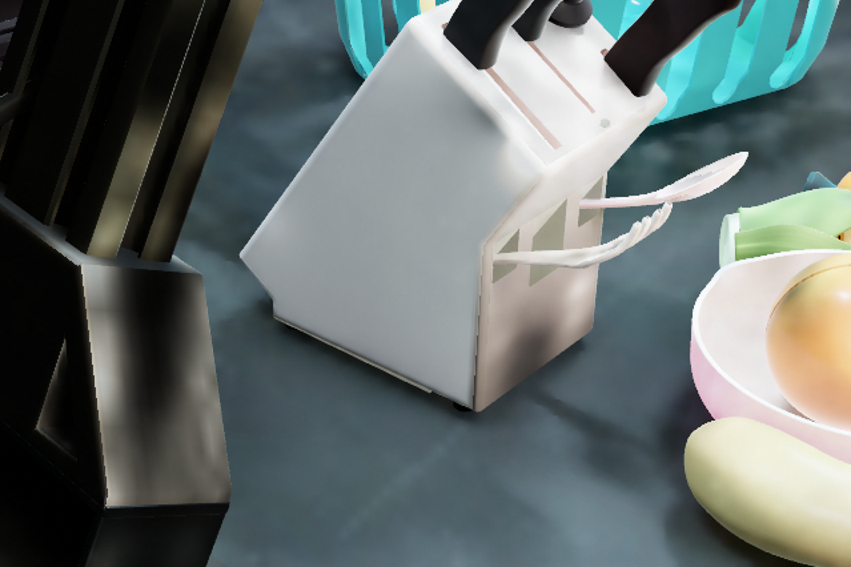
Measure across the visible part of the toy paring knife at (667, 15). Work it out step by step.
Physical size ~ 1.8 cm
Endpoints: (653, 0), (693, 41)
Size in the image = sqrt((693 - 653)**2 + (41 - 0)**2) = 57 px
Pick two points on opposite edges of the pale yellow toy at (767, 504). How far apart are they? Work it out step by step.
Physical size ~ 3.4 cm
Endpoints: (749, 543), (799, 440)
Size in the image = sqrt((799 - 749)**2 + (543 - 440)**2) = 114 px
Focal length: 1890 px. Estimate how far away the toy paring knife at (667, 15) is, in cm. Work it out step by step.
Distance from the camera = focal length * physical size / size in the image = 1890 * 1.8 / 57 = 59.7 cm
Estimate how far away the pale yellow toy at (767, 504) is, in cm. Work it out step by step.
Distance from the camera = focal length * physical size / size in the image = 1890 * 3.4 / 114 = 56.4 cm
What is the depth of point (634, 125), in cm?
59.6
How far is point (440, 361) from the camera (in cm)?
61.9
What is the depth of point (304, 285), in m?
0.649
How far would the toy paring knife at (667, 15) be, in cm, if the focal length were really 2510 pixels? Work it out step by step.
Distance from the camera = focal length * physical size / size in the image = 2510 * 1.8 / 57 = 79.3 cm
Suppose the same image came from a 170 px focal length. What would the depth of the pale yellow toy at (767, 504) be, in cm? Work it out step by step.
Distance from the camera = focal length * physical size / size in the image = 170 * 3.4 / 114 = 5.1 cm
